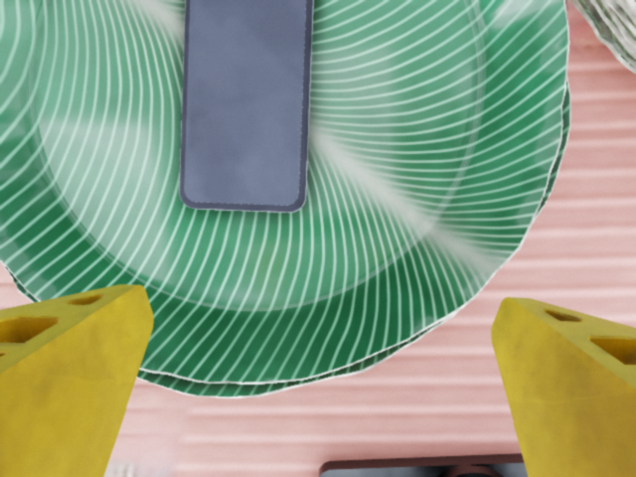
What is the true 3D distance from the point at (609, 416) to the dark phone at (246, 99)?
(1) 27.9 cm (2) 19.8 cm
2
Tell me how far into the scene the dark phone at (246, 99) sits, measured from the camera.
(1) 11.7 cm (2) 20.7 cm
2
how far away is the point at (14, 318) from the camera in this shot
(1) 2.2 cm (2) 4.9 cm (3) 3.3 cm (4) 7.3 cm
4
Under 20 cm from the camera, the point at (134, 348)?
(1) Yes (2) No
1
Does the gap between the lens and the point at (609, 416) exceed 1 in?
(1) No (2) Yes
2
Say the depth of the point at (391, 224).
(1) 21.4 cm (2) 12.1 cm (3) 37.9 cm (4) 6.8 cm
1
